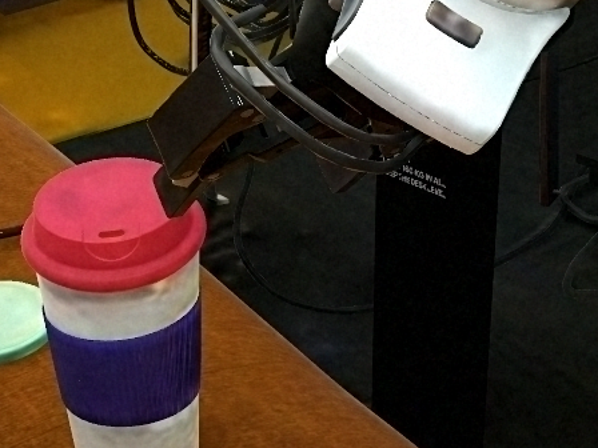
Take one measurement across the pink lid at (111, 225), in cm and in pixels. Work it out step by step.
Real size: about 9.6 cm
Edge pixels: (24, 225), (206, 225)
Size in pixels = 206 - 24 = 182 px
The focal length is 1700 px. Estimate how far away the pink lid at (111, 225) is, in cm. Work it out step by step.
Depth = focal length * real size / size in pixels = 1700 * 9.6 / 182 = 89.7 cm
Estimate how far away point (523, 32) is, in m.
0.611
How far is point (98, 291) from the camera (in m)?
0.850
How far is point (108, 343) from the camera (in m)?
0.873
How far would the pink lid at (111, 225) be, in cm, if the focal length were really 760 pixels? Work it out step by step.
Depth = focal length * real size / size in pixels = 760 * 9.6 / 182 = 40.1 cm
